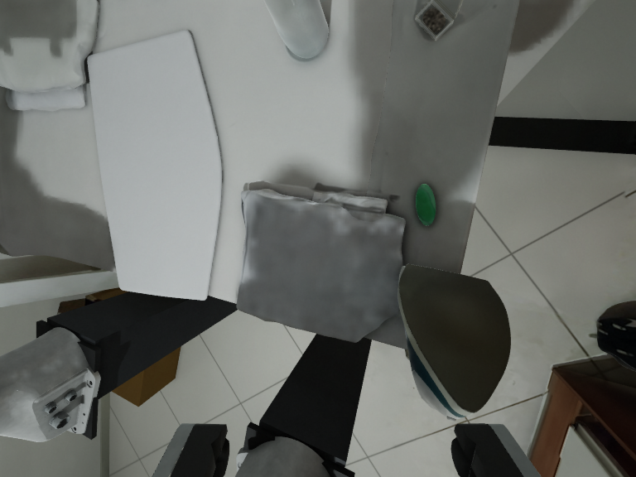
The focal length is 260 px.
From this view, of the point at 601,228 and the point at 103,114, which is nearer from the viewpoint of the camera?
the point at 103,114

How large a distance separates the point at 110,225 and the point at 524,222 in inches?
56.77

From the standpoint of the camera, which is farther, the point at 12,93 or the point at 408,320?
the point at 12,93

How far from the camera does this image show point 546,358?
3.735 ft

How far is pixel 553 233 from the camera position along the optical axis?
3.567 feet

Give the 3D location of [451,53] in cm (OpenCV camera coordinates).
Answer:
(18.3, -25.4, 35.9)

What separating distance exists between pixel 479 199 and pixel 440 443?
1.22m

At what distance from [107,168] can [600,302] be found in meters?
1.72

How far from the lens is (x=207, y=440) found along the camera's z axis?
0.266 ft

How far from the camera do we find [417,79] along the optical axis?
375 millimetres

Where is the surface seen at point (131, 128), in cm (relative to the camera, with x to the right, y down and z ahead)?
(-37.6, -22.1, 52.7)

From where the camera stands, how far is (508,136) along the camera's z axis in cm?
108.9

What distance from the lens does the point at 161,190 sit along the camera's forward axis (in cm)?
52.4

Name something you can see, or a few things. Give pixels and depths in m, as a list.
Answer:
- green oval lid (425, 202): 0.384 m

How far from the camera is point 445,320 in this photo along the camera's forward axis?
0.25m

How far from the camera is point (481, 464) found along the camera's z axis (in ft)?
0.25

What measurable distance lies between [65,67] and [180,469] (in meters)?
0.77

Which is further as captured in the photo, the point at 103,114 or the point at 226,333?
the point at 226,333
